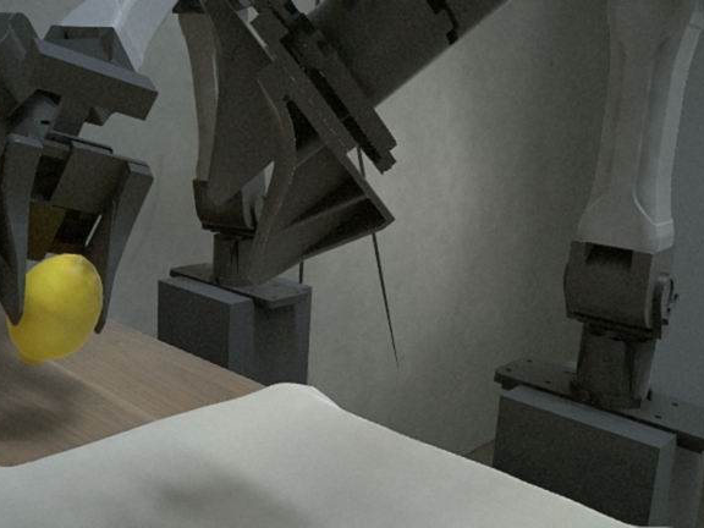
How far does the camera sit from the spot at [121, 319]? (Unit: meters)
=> ~1.482 meters
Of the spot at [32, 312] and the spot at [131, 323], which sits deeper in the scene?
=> the spot at [131, 323]
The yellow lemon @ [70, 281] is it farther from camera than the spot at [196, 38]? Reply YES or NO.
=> NO
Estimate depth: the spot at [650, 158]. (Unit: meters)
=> ~0.616 meters
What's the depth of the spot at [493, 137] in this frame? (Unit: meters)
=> ~2.323 meters
